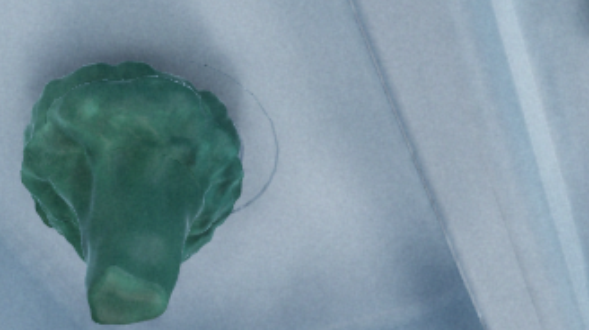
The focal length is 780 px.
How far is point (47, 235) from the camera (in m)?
0.204
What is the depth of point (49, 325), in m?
0.209
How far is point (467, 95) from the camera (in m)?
0.113
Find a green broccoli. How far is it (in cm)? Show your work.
Pixel: (169, 183)
Endpoints: (84, 66), (183, 263)
Size in the image = √((183 - 84)² + (263 - 66)²) = 220 px
True size ≈ 4.6 cm
Distance = focal length × true size / size in the image = 780 × 4.6 / 220 = 16.3 cm
